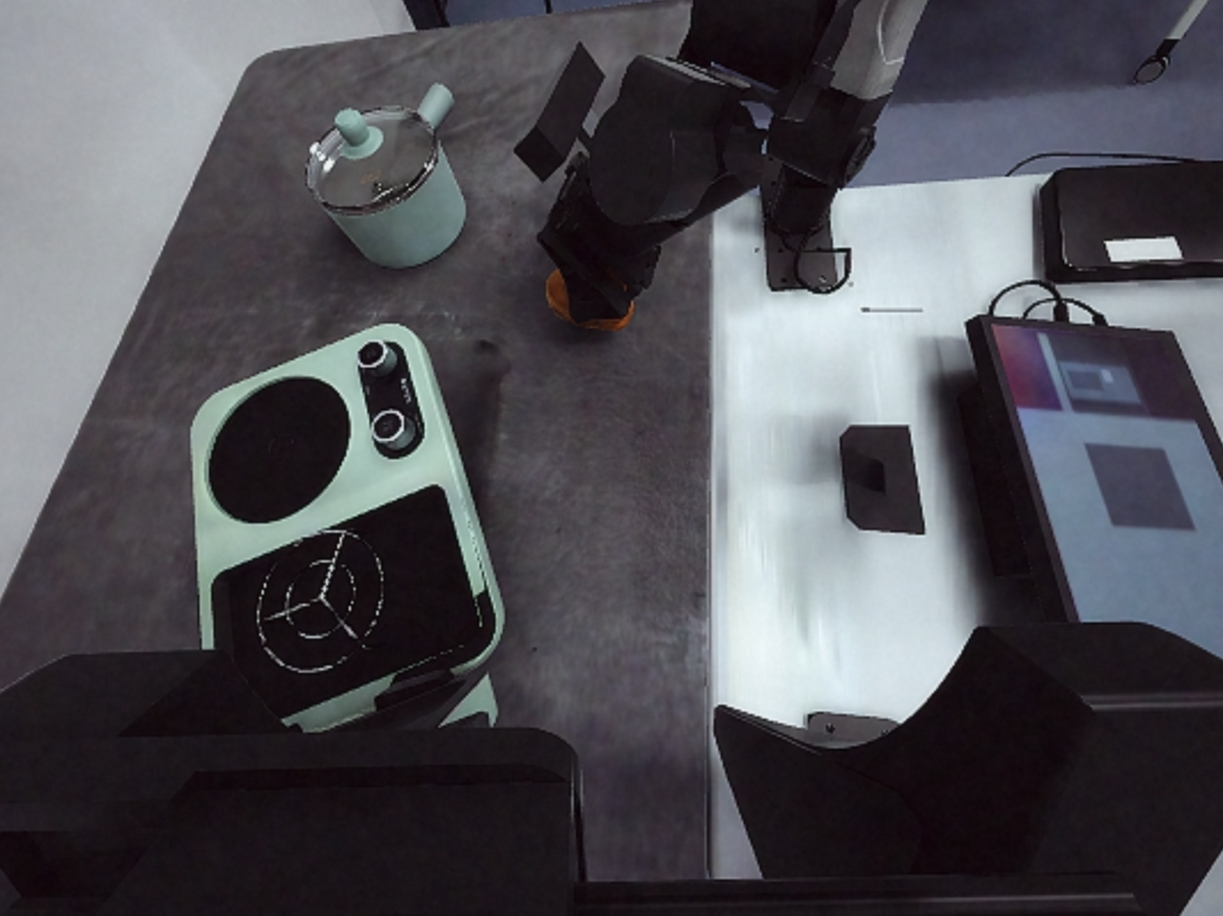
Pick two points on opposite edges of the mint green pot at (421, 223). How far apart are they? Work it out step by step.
Physical span ≈ 14.6 cm
Opposite edges: (351, 240), (458, 187)
Span in the image = √((458 - 351)² + (240 - 187)²) = 119 px
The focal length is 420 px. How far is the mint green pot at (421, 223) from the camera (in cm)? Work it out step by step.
Depth = focal length · physical span / span in the image = 420 · 14.6 / 119 = 51.5 cm
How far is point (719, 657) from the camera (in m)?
0.364
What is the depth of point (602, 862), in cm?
33.2
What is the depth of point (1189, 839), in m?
0.041
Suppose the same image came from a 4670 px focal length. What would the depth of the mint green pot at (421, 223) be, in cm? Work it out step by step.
Depth = focal length · physical span / span in the image = 4670 · 14.6 / 119 = 573.0 cm
